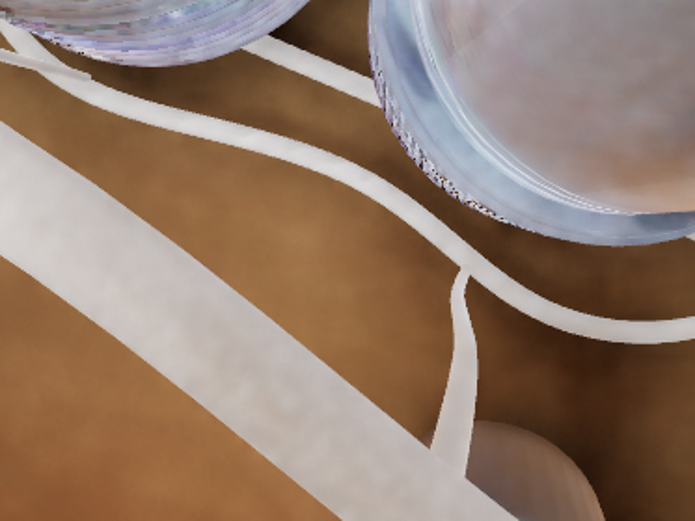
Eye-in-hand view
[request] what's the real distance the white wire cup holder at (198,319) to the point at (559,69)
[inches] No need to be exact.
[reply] Approximately 2 inches.
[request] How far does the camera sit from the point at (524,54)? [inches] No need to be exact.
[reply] Approximately 4 inches.
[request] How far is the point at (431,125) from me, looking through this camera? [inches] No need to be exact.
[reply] Approximately 6 inches.
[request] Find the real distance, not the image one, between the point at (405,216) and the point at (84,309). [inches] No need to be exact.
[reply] Approximately 6 inches.
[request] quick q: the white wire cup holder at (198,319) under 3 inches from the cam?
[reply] Yes.
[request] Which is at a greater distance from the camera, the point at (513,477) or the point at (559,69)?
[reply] The point at (513,477).
